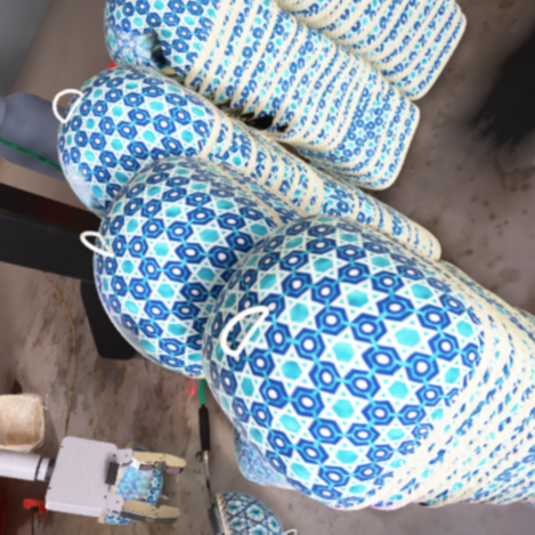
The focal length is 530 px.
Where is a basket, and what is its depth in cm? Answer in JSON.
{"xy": [392, 343], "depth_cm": 36.9}
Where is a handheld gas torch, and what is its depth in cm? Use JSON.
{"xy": [203, 413], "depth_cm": 147.8}
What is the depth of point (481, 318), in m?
0.41
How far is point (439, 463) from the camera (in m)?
0.46
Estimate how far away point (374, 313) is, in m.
0.38
